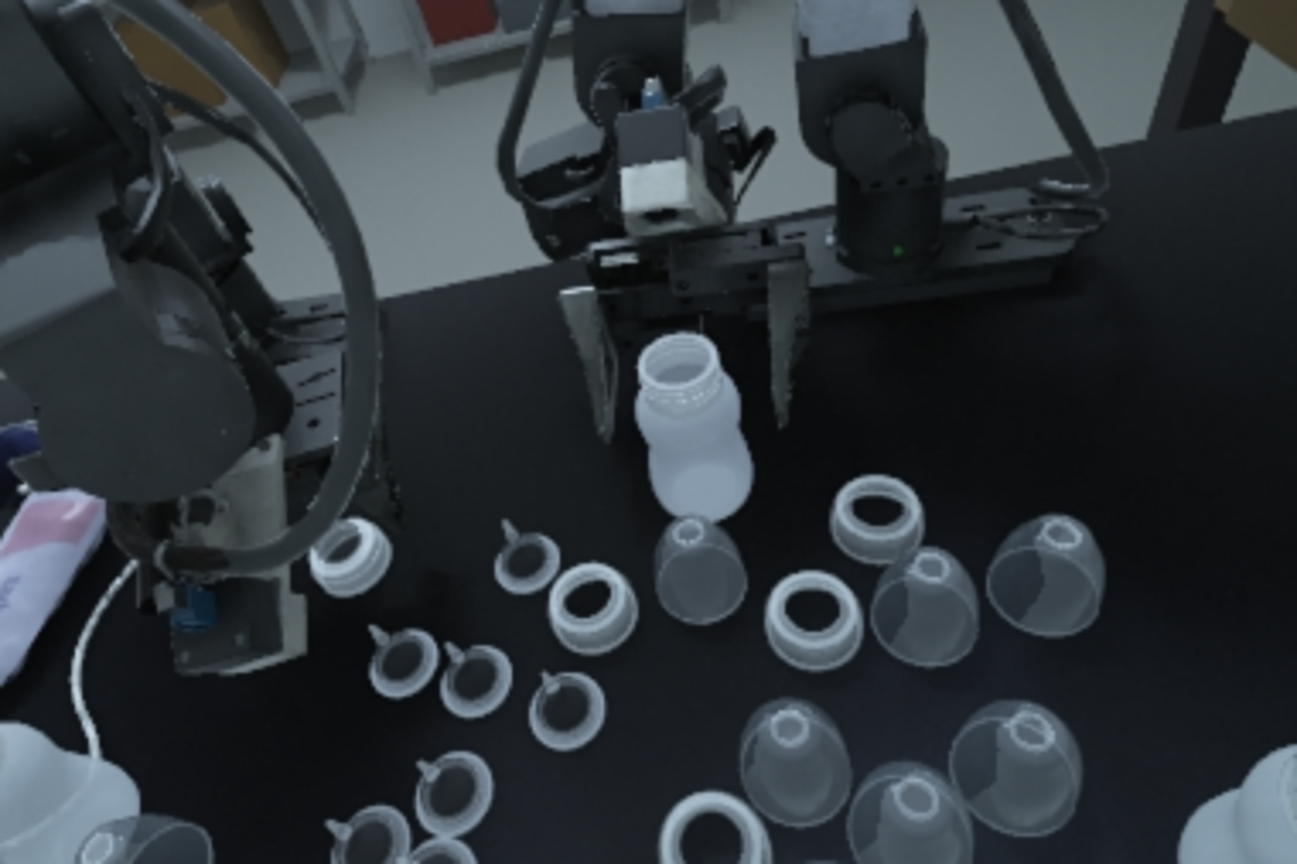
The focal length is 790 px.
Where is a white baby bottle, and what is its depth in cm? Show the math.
Position in the image: (674, 370)
Edges: (643, 437), (739, 419)
Span in pixels = sqrt((739 - 643)^2 + (437 - 419)^2) = 98 px
Real span ≈ 4.6 cm
Depth = focal length * real span / span in pixels = 790 * 4.6 / 98 = 37.1 cm
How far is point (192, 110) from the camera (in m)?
0.522
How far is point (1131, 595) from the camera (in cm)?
34.6
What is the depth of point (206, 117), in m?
0.529
